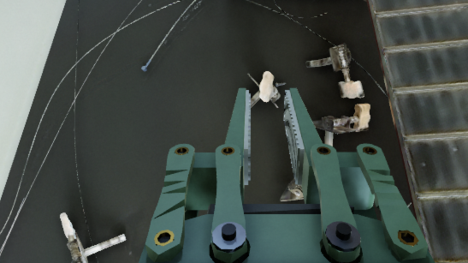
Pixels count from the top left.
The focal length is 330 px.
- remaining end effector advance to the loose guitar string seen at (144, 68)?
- 0.094m
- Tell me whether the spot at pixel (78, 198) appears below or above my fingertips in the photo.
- below
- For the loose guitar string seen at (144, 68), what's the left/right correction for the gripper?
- 0.111m left
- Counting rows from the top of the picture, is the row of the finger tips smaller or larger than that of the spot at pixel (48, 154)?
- smaller
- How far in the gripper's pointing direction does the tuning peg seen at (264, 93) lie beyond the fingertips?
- 0.029m
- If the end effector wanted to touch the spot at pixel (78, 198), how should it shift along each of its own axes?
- 0.156m left; 0.098m down; 0.022m forward
